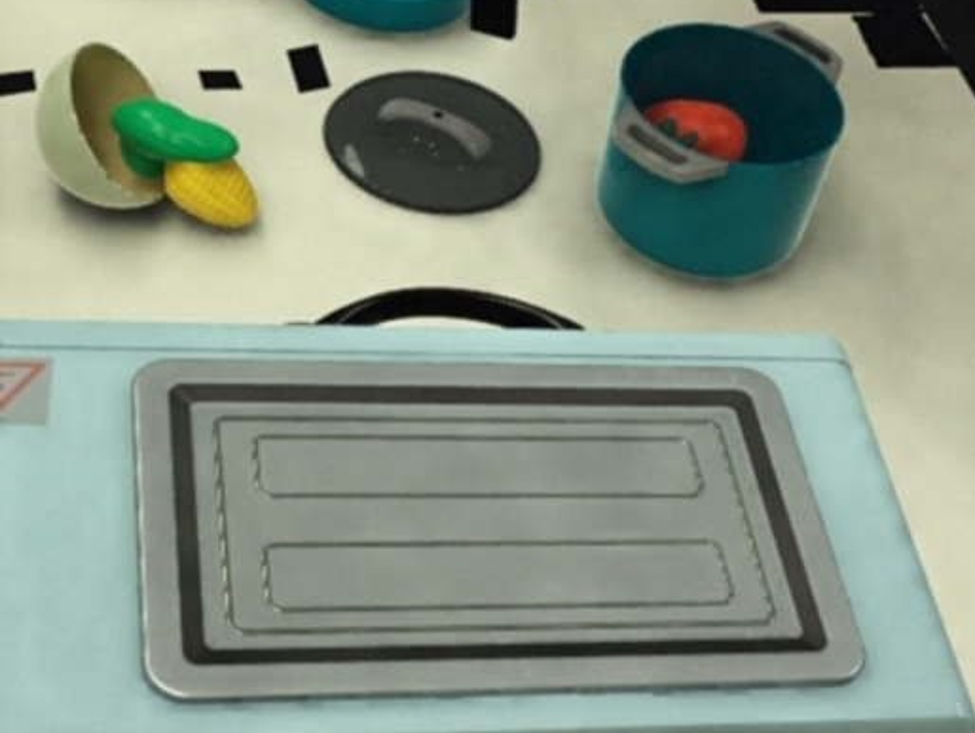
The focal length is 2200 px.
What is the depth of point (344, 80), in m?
1.153
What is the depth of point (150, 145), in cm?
102.0
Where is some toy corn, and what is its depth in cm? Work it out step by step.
Location: (188, 162)
Edge pixels: (117, 106), (257, 207)
Apparent span = sqrt((257 - 117)**2 + (207 - 106)**2) = 173 px
True span ~ 8.0 cm
Depth = focal length * true span / apparent span = 2200 * 8.0 / 173 = 101.7 cm
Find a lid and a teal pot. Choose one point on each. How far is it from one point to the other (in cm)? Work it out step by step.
Lid: pixel (492, 164), depth ~ 111.0 cm
Teal pot: pixel (666, 188), depth ~ 105.3 cm
Difference in the image plane ~ 8.8 cm
Depth difference = 111.0 - 105.3 = 5.7 cm
Straight-line distance = sqrt(difference in the image plane**2 + depth difference**2) = sqrt(8.8**2 + 5.7**2) = 10.5 cm
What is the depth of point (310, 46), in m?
1.168
